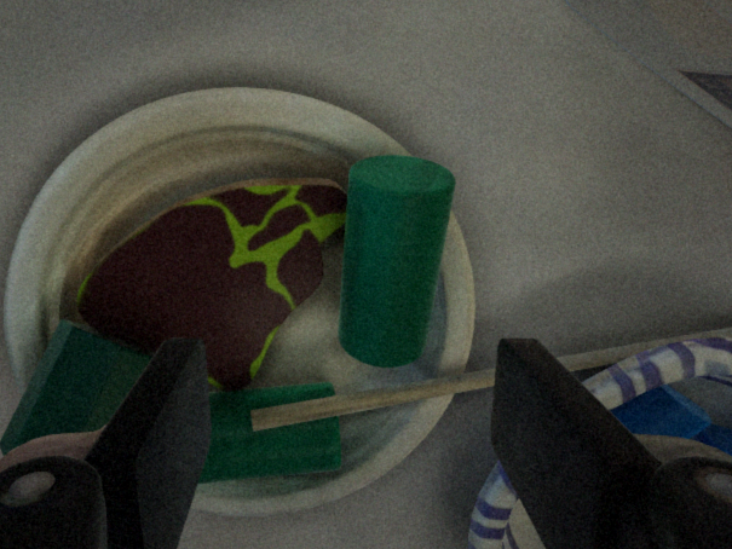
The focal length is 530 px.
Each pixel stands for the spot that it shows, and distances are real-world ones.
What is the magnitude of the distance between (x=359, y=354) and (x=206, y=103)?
89 millimetres

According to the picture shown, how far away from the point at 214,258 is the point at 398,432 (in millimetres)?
90

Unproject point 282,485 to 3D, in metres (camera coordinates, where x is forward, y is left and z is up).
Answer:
(0.195, 0.032, -0.077)

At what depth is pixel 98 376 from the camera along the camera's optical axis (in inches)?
5.55

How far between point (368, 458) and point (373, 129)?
0.379 ft

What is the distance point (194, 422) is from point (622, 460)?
0.198 feet

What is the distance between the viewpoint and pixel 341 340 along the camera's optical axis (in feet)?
0.566

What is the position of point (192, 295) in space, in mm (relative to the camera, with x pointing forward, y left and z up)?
(166, 56, -7)

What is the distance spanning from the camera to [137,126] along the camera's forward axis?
5.71 inches

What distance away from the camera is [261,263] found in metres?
0.166

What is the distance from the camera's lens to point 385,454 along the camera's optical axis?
19.4cm

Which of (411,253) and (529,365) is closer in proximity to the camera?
(529,365)

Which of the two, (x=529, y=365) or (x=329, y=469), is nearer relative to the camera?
(x=529, y=365)

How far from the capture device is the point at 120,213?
0.533ft

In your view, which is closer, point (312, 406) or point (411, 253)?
point (411, 253)

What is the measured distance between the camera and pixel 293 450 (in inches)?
6.71

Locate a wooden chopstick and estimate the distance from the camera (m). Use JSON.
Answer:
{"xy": [405, 396], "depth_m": 0.178}

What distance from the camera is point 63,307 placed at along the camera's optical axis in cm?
16.4

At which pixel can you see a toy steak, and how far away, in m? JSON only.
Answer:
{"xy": [205, 255], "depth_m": 0.162}

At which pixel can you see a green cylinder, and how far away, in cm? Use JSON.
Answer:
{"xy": [386, 330], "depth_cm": 16.0}
